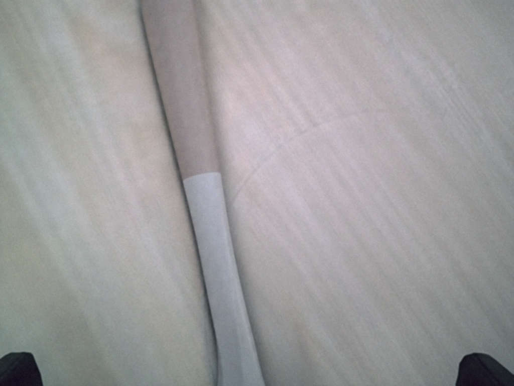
Operator: How far across, left or right, is point (137, 97) from the jaws? Use inches.
Robot: 2.0 inches to the left
Operator: what's the in-plane offset to point (113, 58) from the tool tip's line
Use inches.
Robot: 2.4 inches to the left, 1.4 inches up
Operator: If we only count the gripper's forward direction, how far is point (21, 298) from the fingertips? Use inches.
Robot: 2.3 inches
